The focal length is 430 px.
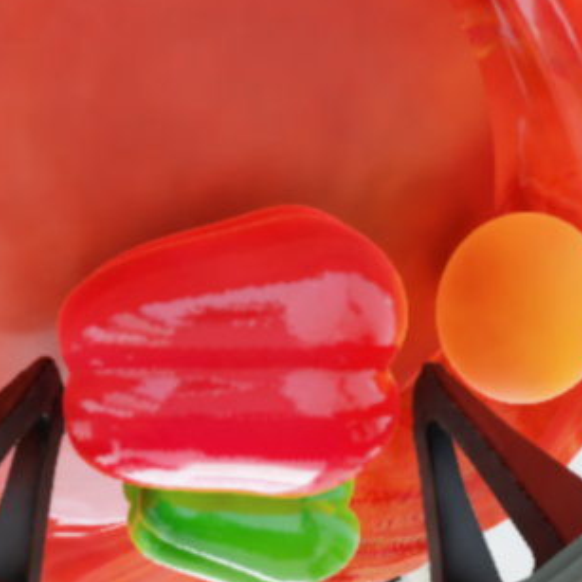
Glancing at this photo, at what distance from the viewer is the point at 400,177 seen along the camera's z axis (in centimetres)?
13.3

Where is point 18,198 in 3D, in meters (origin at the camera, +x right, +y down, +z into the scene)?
(-0.060, -0.019, 0.081)

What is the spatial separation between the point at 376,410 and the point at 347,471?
0.016 meters

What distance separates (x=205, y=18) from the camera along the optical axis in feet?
0.252

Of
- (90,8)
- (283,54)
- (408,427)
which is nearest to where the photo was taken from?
(90,8)

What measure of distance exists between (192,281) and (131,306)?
0.037 ft

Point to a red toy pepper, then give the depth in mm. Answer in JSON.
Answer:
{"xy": [258, 298], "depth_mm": 73}

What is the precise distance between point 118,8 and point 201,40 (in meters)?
0.020

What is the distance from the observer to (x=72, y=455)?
145 mm

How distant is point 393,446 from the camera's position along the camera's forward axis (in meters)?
0.232

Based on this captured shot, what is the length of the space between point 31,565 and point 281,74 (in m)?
0.130

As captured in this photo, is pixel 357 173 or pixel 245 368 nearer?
pixel 245 368

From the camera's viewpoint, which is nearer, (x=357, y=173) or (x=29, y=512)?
(x=29, y=512)

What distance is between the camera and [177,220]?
10.4 centimetres

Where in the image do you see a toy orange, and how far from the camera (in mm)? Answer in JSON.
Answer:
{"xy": [535, 298], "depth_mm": 124}

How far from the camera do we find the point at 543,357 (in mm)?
125

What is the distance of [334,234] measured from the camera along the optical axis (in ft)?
0.268

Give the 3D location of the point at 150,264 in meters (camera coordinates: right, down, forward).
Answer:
(-0.025, -0.004, 0.074)

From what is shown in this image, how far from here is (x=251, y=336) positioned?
0.240ft
